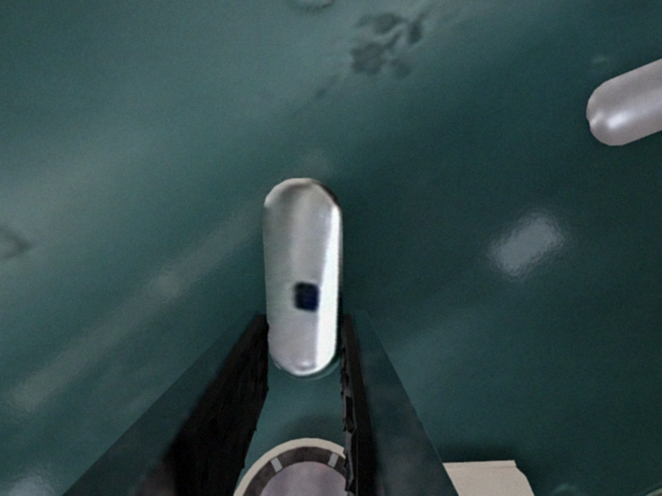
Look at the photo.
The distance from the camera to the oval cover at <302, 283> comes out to 9 cm.
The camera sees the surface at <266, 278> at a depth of 9 cm.
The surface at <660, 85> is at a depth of 11 cm.
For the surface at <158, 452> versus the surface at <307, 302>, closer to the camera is the surface at <158, 452>.
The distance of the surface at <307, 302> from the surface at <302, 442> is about 5 cm.
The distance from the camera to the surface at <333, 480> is 10 cm.
